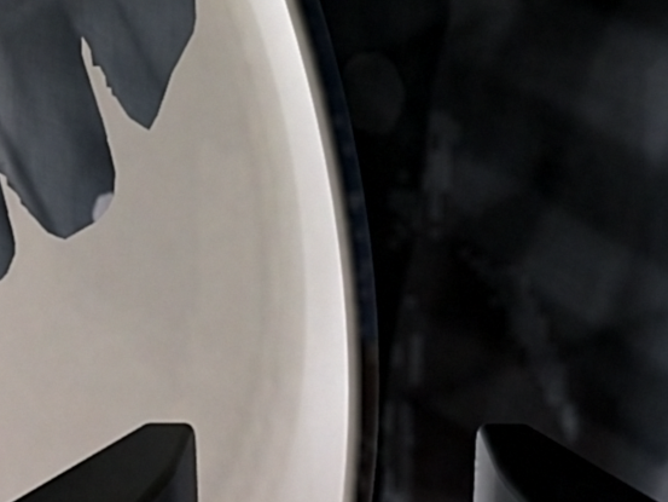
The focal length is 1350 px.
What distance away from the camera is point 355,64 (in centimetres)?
15.3

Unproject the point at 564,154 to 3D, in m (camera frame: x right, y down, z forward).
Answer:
(0.024, -0.010, 0.139)

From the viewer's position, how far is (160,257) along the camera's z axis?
0.18 m

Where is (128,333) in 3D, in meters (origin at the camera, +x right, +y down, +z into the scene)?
(-0.029, 0.011, 0.188)

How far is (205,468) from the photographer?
0.18 meters

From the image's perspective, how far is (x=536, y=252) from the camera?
5.67 inches

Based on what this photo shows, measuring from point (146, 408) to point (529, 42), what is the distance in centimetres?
8.2

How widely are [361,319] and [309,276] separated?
27mm

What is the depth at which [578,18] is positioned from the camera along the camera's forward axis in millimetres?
135

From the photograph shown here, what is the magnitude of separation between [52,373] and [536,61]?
0.10 m

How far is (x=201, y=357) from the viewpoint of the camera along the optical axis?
17.9cm

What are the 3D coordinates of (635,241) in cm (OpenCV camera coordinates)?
(3.0, -0.1, 13.6)

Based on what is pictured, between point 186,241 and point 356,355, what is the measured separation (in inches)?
2.06

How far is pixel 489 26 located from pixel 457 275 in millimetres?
29

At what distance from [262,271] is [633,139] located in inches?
2.07

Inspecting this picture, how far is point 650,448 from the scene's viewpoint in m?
0.14

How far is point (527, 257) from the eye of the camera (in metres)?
0.14

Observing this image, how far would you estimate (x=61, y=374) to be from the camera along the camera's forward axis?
20.1cm
